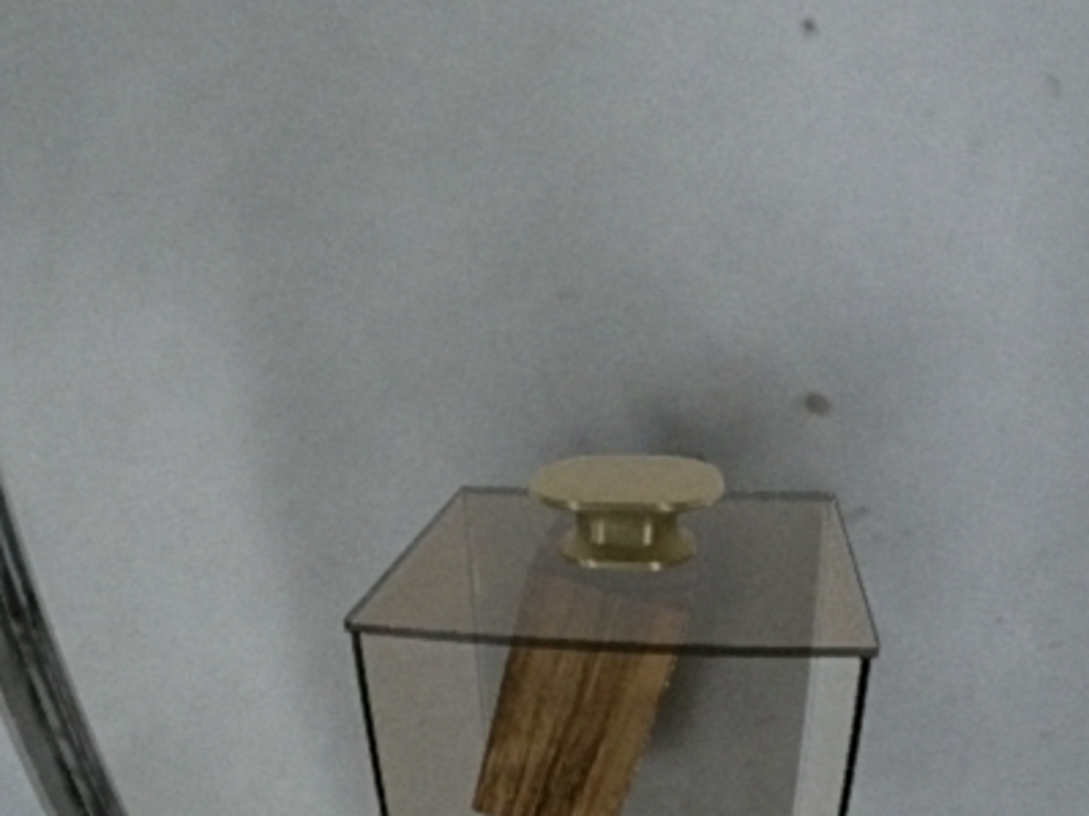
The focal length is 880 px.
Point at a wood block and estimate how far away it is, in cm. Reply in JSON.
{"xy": [593, 724], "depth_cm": 15.5}
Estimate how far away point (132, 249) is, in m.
0.186
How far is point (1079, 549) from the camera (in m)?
0.157
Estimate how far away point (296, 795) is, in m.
0.218
